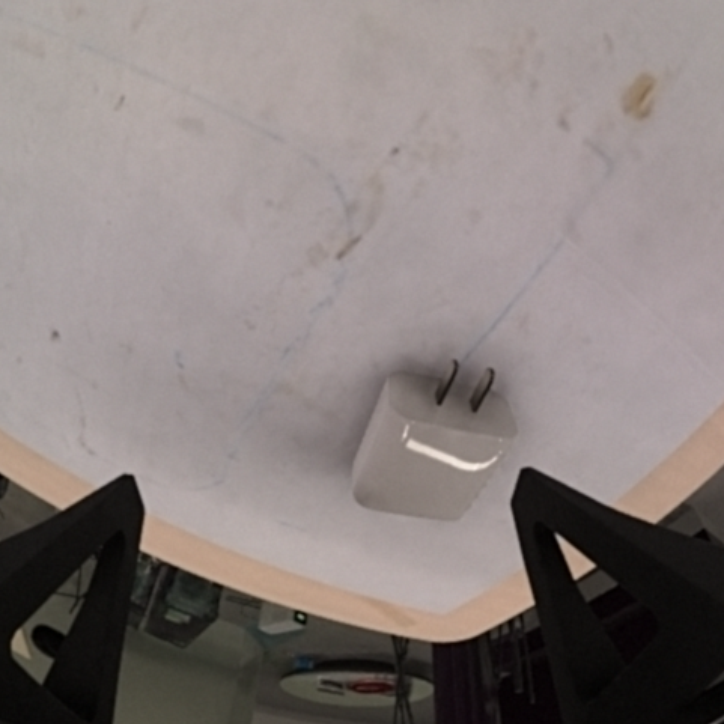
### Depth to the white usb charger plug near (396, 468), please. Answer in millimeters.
Around 152 mm

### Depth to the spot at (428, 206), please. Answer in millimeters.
Around 129 mm

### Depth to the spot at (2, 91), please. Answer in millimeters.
Around 102 mm

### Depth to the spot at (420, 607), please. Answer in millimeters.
Around 274 mm

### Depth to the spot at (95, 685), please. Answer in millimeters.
Around 70 mm

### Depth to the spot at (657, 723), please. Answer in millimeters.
Around 51 mm

